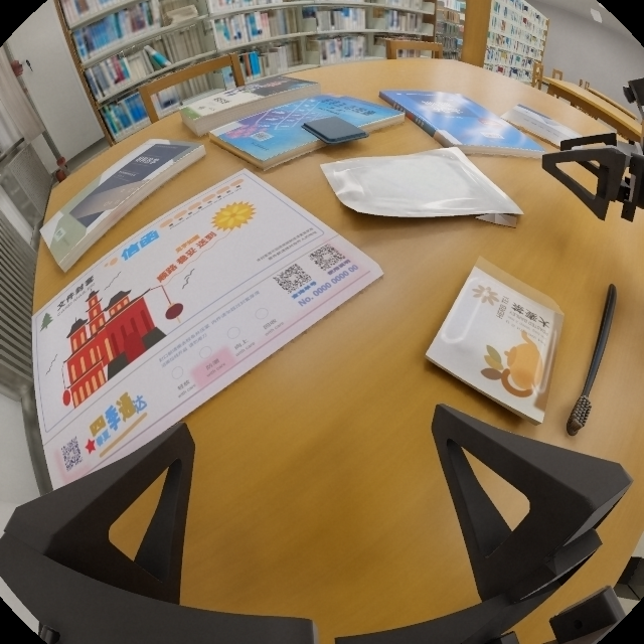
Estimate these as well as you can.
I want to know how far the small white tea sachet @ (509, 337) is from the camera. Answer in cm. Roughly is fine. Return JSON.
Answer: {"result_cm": 17}
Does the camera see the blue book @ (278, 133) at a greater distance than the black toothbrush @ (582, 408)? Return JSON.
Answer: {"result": true}
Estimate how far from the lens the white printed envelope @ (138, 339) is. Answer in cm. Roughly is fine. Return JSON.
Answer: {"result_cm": 20}
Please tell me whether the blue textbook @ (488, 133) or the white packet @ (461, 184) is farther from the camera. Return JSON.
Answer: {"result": "blue textbook"}
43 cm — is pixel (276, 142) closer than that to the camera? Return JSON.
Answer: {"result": true}
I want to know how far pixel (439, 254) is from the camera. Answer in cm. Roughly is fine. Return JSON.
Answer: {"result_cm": 23}
